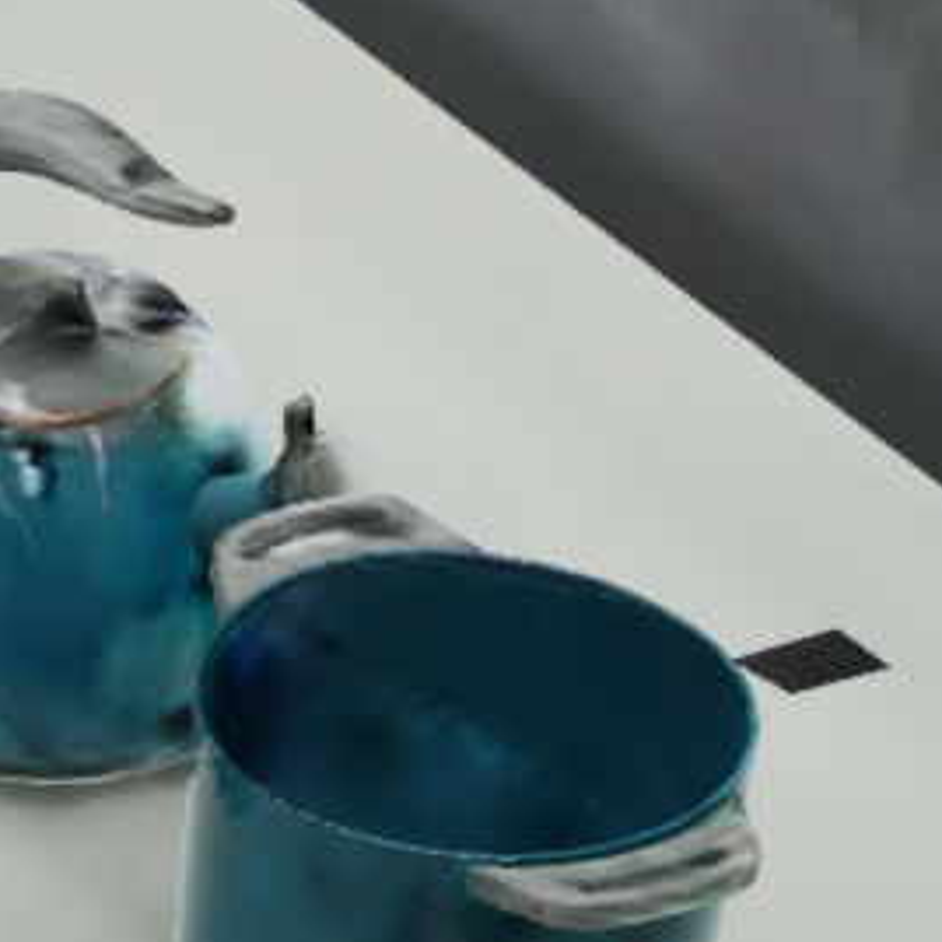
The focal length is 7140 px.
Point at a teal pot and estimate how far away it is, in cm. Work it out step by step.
Location: (383, 772)
Endpoints: (185, 800), (745, 800)
Apparent size = 745 - 185 = 560 px
True size ≈ 11.0 cm
Distance = focal length × true size / apparent size = 7140 × 11.0 / 560 = 140.2 cm
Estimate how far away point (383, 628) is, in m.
1.471
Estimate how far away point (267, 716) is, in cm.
146.4
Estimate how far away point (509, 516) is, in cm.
163.3
